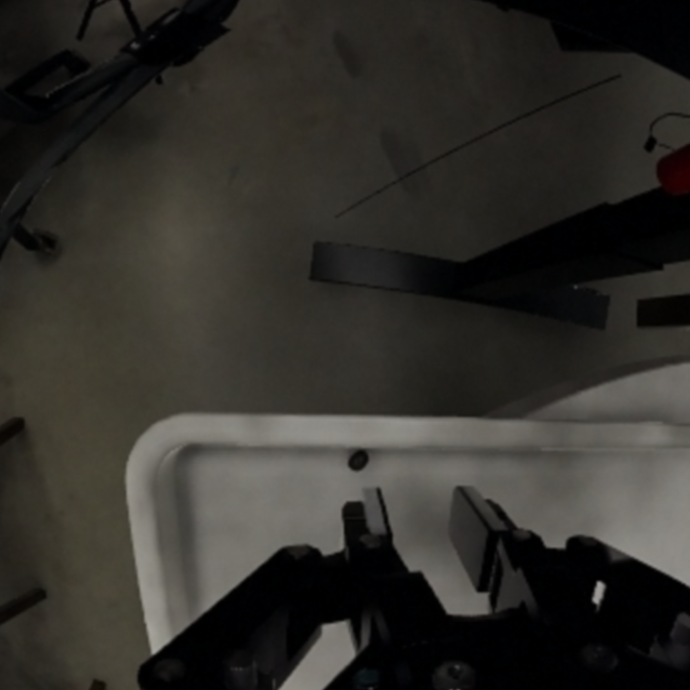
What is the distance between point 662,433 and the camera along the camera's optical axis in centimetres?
18.6

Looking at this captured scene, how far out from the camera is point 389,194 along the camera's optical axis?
0.931 metres

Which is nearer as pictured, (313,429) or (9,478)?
(313,429)

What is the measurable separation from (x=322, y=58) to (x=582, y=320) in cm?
77.2

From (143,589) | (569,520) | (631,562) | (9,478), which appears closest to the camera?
(631,562)

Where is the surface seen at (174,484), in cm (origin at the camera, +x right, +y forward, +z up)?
(-7.5, 19.2, -6.0)

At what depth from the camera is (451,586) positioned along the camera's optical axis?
0.208 metres

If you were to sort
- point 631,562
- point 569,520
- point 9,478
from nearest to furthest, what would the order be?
point 631,562 < point 569,520 < point 9,478

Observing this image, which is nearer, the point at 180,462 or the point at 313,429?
the point at 313,429

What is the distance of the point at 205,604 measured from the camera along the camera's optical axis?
0.659 feet

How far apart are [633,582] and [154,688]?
4.21 inches

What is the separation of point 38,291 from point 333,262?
0.644 metres

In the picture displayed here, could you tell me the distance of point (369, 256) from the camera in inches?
34.05

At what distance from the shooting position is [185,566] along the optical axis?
196 millimetres

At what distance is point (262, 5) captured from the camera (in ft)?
2.967

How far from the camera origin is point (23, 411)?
2.939ft

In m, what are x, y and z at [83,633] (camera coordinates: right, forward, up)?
(-0.673, 0.913, -0.704)

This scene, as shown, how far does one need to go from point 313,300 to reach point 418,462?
0.742 meters

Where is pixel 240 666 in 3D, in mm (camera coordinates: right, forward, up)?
(-18, 66, -54)

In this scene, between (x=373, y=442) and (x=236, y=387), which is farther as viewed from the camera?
(x=236, y=387)

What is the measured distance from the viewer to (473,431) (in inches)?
7.07

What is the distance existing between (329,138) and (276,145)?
108mm

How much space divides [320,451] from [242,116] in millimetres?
907
